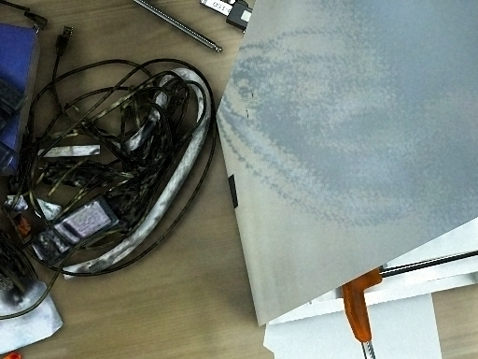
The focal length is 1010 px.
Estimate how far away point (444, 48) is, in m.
0.523
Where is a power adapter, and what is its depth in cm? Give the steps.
Pixel: (88, 213)
Opposite edges: (64, 237), (111, 208)
Span in pixels = sqrt((111 - 64)**2 + (237 - 208)**2) = 55 px
True span ~ 7.1 cm
Distance = focal length * true span / span in pixels = 1010 * 7.1 / 55 = 130.4 cm
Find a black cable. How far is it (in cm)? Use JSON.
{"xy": [41, 22], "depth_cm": 137.5}
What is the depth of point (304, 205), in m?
0.922
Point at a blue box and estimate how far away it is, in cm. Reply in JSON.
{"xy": [19, 138], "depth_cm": 129.6}
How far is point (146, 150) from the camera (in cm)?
133.9
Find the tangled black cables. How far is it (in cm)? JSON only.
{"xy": [80, 172], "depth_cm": 133.1}
